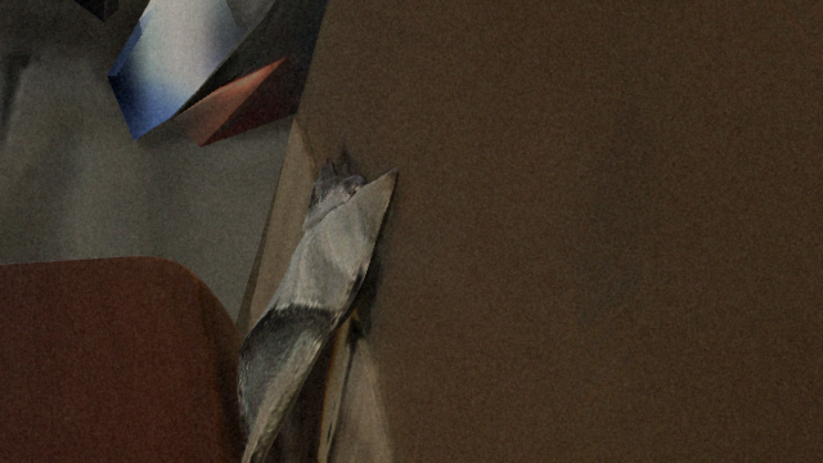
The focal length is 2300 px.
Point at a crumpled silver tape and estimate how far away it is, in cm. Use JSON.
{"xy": [306, 301], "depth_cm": 41.1}
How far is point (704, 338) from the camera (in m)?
0.25
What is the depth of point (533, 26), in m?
0.33
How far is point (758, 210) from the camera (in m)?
0.24
